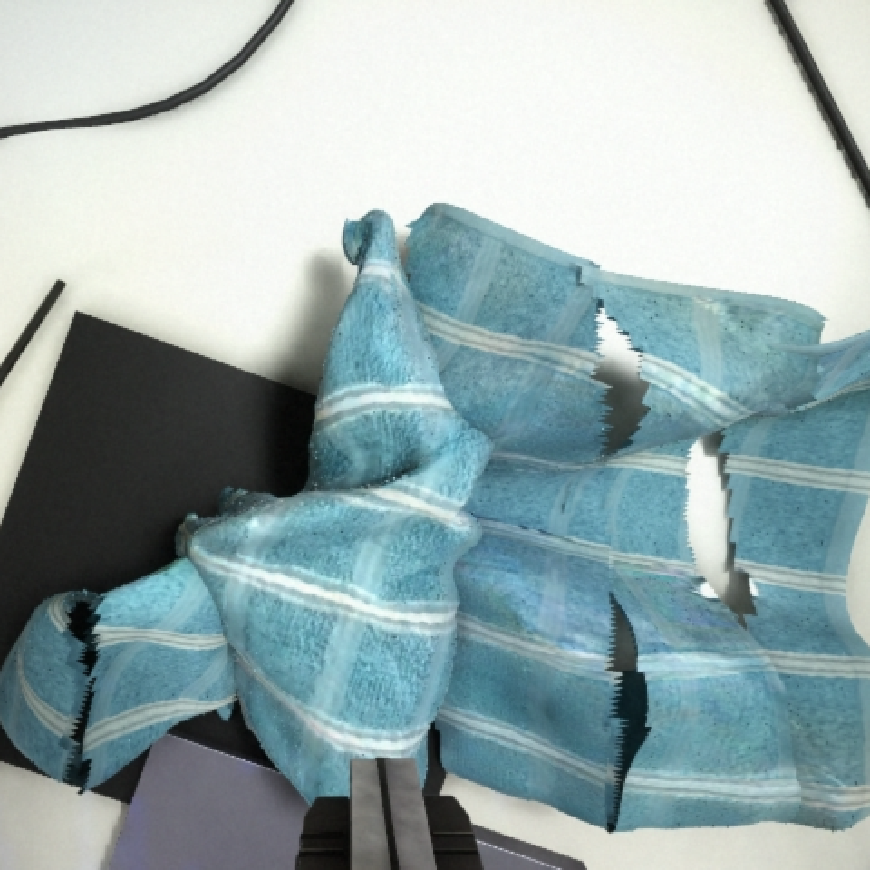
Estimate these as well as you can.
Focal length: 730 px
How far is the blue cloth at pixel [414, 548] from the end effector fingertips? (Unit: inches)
7.6 in

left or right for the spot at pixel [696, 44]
right

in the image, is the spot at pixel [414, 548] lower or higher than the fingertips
higher

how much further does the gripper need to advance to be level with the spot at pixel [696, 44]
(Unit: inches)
11.8 in

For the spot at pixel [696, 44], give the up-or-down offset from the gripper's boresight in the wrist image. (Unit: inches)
up by 9.8 in

